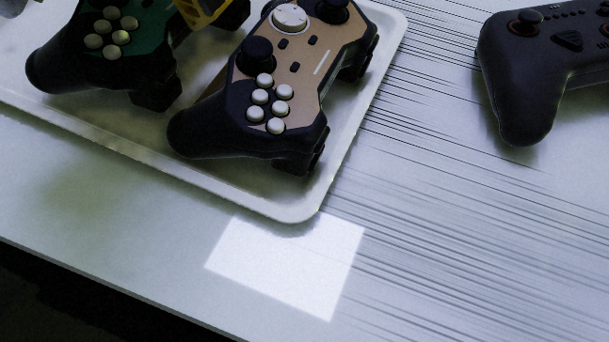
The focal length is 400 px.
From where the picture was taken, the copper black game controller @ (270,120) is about 0.212m away.
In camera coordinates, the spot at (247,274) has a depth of 0.217m.
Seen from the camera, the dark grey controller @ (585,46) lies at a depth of 0.263m.
